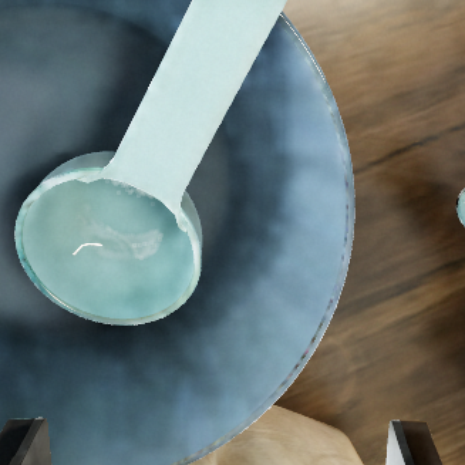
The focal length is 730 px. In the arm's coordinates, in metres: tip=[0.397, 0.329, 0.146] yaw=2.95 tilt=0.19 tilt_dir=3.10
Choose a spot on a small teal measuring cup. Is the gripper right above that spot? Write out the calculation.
Small teal measuring cup: pixel (118, 273)
Going straight down, the gripper lands at: (176, 261)
Offset right in the image ≈ -0.021 m
Offset up in the image ≈ -0.006 m
Image right, in the arm's axes = (cos(yaw), sin(yaw)) = (cos(2.95), sin(2.95)) = (-0.982, 0.190)
Image up, in the arm's axes = (-sin(yaw), cos(yaw)) = (-0.190, -0.982)
Move = offset right × image right + offset up × image up = -0.021 × (-0.982, 0.190) + (-0.006) × (-0.190, -0.982) = (0.022, 0.002) m
New position = tip + move = (0.397, 0.329) + (0.022, 0.002) = (0.419, 0.331) m
Length of the move = √(0.022² + 0.002²) = 0.022 m
Lined up (within 0.02 m)? 0.022 ≥ 0.02, so no
